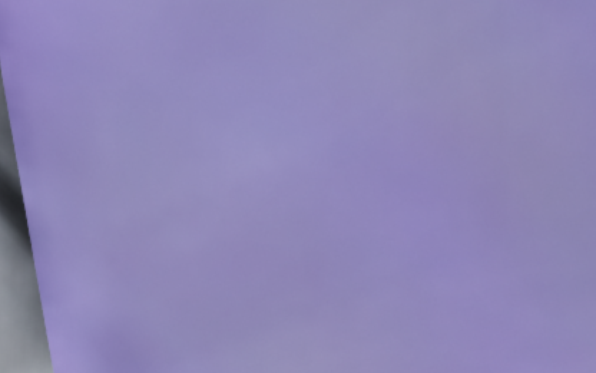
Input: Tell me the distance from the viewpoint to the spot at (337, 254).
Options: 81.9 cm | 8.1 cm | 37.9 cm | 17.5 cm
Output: 8.1 cm
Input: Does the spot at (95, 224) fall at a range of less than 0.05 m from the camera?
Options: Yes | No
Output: No
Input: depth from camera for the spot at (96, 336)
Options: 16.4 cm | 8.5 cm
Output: 8.5 cm
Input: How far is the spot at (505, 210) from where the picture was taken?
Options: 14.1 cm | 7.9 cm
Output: 7.9 cm
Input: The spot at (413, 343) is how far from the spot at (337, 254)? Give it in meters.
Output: 0.007 m
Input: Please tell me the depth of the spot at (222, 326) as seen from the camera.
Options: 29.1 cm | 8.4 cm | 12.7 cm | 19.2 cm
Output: 8.4 cm
